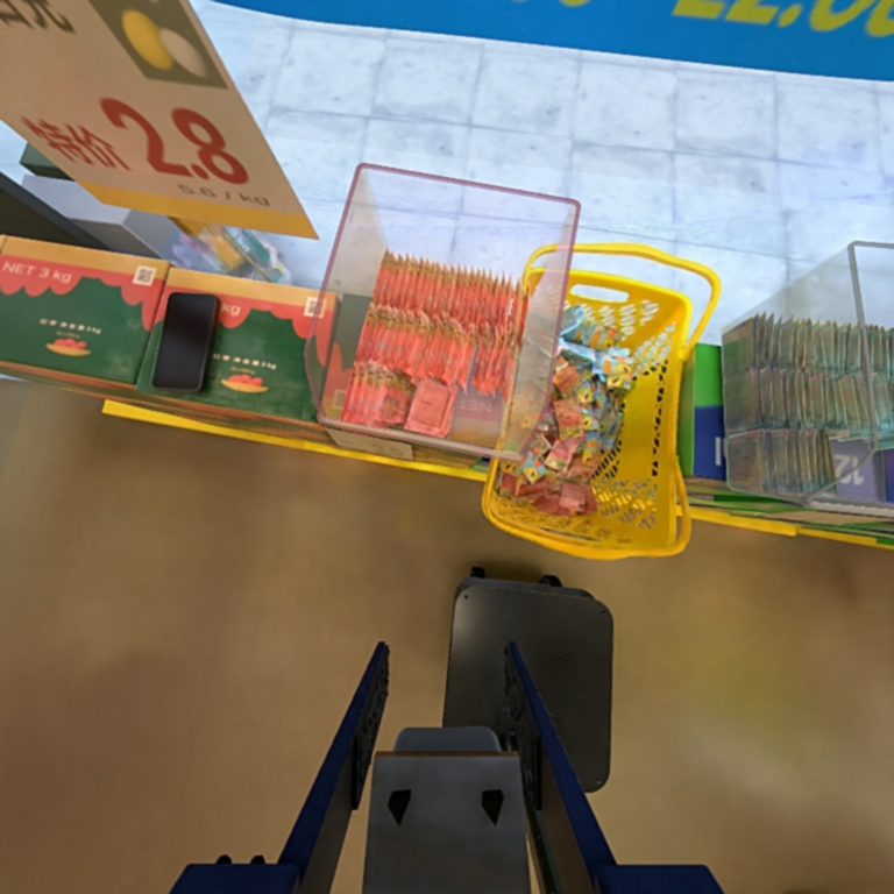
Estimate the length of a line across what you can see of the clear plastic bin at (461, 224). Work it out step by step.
True size ≈ 25.6 cm
Opposite edges: (320, 291), (559, 333)
Size in pixels = √((559 − 320)² + (333 − 291)²) = 243 px
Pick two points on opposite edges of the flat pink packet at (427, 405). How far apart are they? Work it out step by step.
True size ≈ 8.0 cm
Opposite edges: (420, 433), (434, 380)
Size in pixels = √((434 − 420)² + (433 − 380)²) = 55 px
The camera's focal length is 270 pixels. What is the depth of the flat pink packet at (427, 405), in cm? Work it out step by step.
Distance = focal length × true size / size in pixels = 270 × 8.0 / 55 = 39.3 cm
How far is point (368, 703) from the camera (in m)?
0.111
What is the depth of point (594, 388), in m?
0.603
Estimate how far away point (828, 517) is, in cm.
34.0
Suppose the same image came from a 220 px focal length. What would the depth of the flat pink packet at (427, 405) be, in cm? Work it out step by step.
Distance = focal length × true size / size in pixels = 220 × 8.0 / 55 = 32.0 cm
